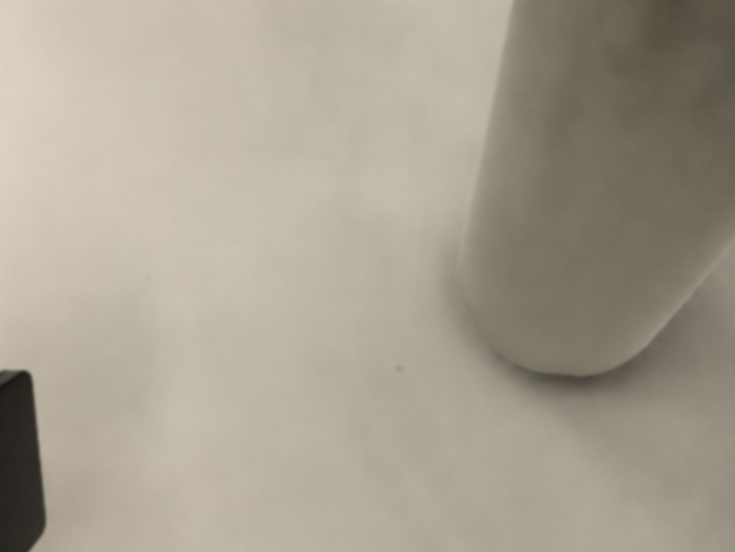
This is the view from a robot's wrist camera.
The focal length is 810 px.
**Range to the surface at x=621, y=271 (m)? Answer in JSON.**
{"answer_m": 0.190}

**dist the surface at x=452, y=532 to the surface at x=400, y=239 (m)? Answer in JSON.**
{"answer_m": 0.102}

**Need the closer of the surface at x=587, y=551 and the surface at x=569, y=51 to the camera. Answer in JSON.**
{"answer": "surface at x=569, y=51"}

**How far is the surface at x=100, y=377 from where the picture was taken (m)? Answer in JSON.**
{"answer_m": 0.266}

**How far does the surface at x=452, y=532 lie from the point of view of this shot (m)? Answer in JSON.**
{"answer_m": 0.244}

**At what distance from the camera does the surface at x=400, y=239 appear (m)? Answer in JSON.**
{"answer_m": 0.289}

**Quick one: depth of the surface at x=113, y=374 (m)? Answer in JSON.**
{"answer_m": 0.267}

